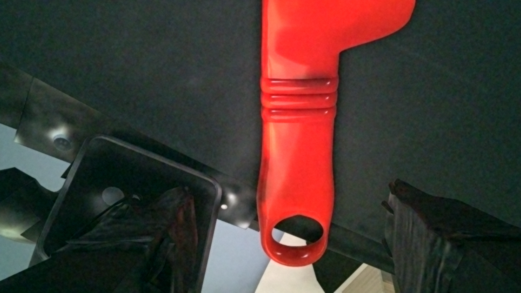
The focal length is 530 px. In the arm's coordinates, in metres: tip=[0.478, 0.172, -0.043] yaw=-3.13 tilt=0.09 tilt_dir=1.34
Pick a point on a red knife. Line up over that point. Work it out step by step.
Red knife: at (316, 36)
Going straight down, the gripper lands at: (284, 73)
Error right in the image ≈ 0.009 m
Error up in the image ≈ 0.010 m
Image right, in the arm's axes = (cos(yaw), sin(yaw)) = (cos(-3.13), sin(-3.13)) = (-1.000, -0.012)
Image up, in the arm's axes = (-sin(yaw), cos(yaw)) = (0.012, -1.000)
Move = error right × image right + error up × image up = 0.009 × (-1.000, -0.012) + 0.010 × (0.012, -1.000) = (-0.009, -0.010) m
Goal = tip + move = (0.478, 0.172) + (-0.009, -0.010) = (0.469, 0.162) m
Length of the move = √((-0.009)² + (-0.010)²) = 0.013 m
Lined up to begin with (within 0.02 m)? 0.013 < 0.02, so yes
